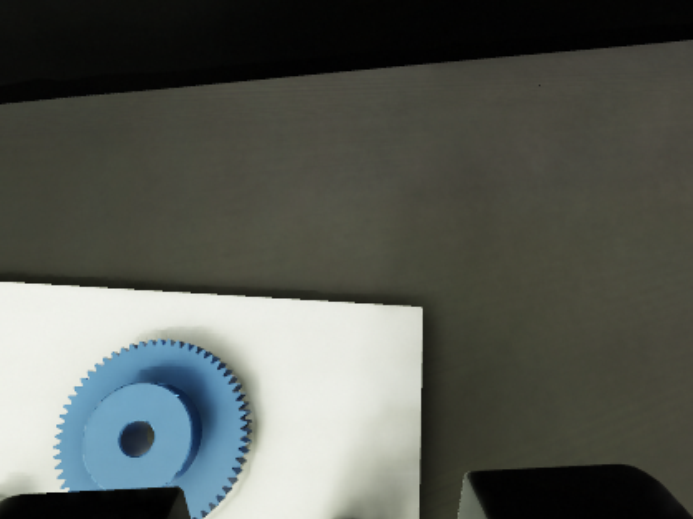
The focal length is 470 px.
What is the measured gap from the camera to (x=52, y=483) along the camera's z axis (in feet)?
0.514

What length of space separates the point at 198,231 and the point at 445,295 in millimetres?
102

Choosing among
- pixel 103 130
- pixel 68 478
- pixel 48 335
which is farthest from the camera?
pixel 103 130

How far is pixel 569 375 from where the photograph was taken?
6.84 inches

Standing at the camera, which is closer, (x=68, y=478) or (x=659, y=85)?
(x=68, y=478)

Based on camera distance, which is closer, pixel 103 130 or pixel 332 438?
pixel 332 438

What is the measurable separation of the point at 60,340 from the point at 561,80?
231 mm

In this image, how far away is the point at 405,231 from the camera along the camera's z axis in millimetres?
190

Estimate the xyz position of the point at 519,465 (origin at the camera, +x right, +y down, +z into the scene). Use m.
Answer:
(0.061, 0.073, 0.165)

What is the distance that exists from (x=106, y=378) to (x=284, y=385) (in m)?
0.059

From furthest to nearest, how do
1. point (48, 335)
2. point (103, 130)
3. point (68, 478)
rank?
1. point (103, 130)
2. point (48, 335)
3. point (68, 478)

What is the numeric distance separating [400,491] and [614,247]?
0.125 m

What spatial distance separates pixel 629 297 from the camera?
18.2cm

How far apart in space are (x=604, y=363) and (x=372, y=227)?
101mm

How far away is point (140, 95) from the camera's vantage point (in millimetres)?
208

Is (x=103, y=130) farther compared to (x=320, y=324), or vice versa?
(x=103, y=130)

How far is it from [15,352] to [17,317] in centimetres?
1.3

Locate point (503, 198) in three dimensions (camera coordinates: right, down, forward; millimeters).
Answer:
(64, -25, 194)

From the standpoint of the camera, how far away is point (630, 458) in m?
0.166

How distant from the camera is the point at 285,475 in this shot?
157 millimetres

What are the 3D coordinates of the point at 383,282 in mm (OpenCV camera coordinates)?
(15, 9, 184)

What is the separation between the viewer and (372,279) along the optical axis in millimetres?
184

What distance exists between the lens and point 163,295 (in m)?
0.175
